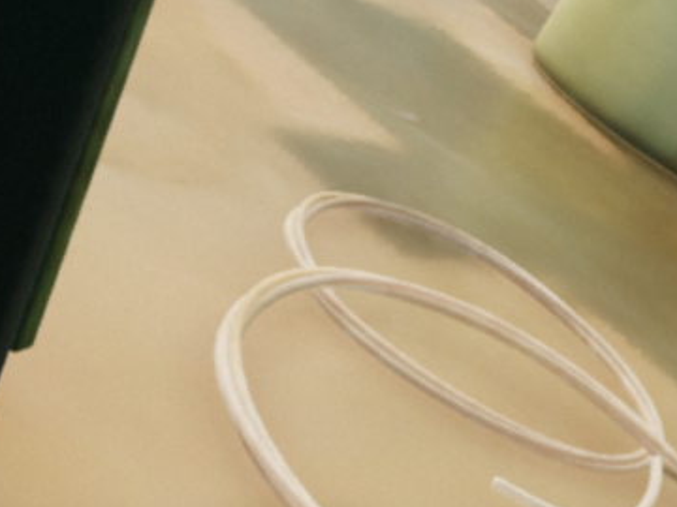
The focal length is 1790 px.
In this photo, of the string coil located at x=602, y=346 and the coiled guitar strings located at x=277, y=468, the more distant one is the string coil.
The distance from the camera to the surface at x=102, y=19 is 10cm.
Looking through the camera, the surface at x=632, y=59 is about 39cm away.
